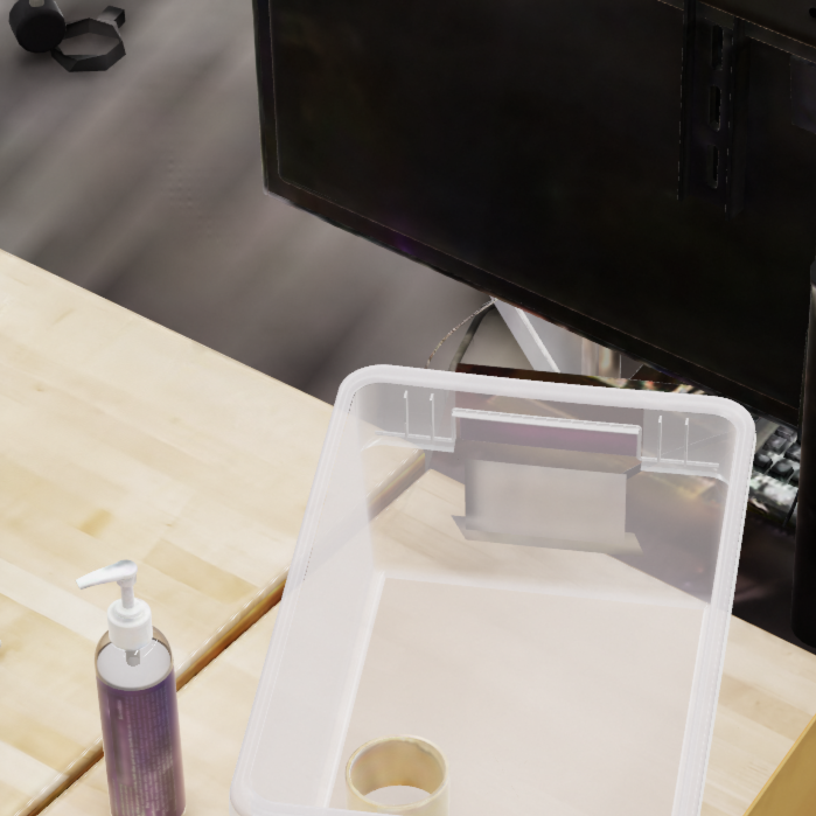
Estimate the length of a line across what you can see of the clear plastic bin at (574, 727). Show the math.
True size ≈ 27.0 cm
Edge pixels: (268, 648), (715, 712)
Apparent size = √((715 − 268)² + (712 − 648)²) = 452 px
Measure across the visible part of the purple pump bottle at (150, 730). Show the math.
True size ≈ 4.8 cm
Edge pixels: (101, 736), (179, 728)
Apparent size = √((179 − 101)² + (736 − 728)²) = 78 px
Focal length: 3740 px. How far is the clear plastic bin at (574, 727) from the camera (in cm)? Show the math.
Depth = focal length × true size / apparent size = 3740 × 27.0 / 452 = 223.4 cm
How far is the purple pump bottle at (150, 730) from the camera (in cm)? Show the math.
Depth = focal length × true size / apparent size = 3740 × 4.8 / 78 = 230.2 cm
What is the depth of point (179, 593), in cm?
249.6
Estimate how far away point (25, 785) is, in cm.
236.7
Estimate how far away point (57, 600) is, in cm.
248.9
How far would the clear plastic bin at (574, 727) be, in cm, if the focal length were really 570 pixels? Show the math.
Depth = focal length × true size / apparent size = 570 × 27.0 / 452 = 34.0 cm
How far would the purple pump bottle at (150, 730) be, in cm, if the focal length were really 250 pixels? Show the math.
Depth = focal length × true size / apparent size = 250 × 4.8 / 78 = 15.4 cm
